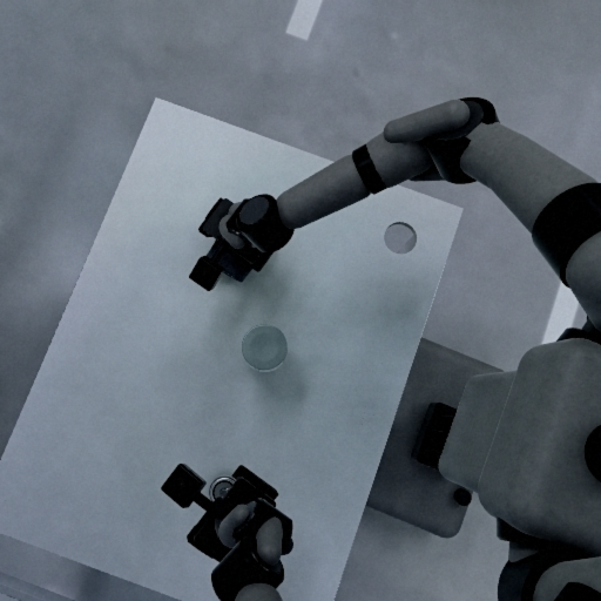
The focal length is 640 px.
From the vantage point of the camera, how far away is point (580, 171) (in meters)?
0.626

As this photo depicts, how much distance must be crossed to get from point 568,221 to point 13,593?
1116 millimetres

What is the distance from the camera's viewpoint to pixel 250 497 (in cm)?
85.2

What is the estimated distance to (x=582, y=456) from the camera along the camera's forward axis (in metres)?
0.592

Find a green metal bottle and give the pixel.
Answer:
(256, 350)

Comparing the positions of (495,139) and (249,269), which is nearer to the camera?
(495,139)

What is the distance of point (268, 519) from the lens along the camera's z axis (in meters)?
0.735

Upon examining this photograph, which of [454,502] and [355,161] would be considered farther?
[454,502]

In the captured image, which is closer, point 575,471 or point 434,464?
point 575,471

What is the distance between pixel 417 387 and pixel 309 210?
971 mm

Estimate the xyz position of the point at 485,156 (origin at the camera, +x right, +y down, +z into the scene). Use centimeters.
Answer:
(20.4, -15.9, 70.4)

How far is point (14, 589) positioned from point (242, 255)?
2.409 feet

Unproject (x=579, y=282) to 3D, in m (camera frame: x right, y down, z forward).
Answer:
(0.251, -0.016, 0.572)

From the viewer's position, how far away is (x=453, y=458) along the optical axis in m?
0.910

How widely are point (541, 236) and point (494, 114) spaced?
0.192m

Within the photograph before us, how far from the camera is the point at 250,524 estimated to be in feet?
2.395

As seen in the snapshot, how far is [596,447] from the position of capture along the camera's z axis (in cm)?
57.2

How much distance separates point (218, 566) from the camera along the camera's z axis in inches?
27.73
